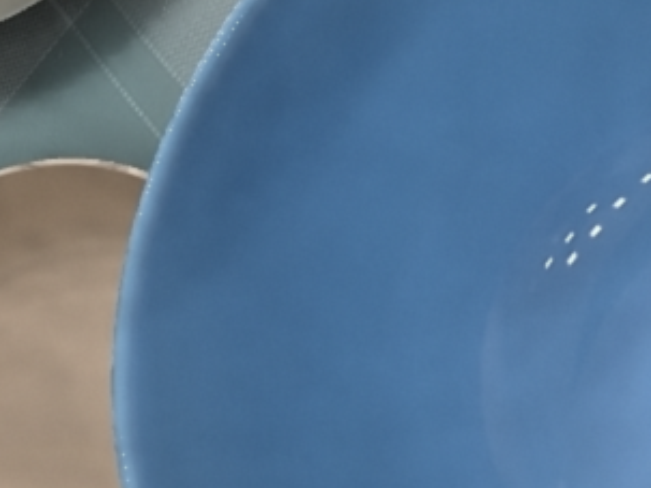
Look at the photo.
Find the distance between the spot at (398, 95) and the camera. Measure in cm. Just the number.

31.3

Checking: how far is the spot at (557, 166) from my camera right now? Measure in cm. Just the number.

32.5

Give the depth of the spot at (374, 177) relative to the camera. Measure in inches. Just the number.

12.5

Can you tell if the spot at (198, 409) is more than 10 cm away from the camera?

Yes

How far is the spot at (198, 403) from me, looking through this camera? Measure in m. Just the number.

0.289

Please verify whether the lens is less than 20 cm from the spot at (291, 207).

No

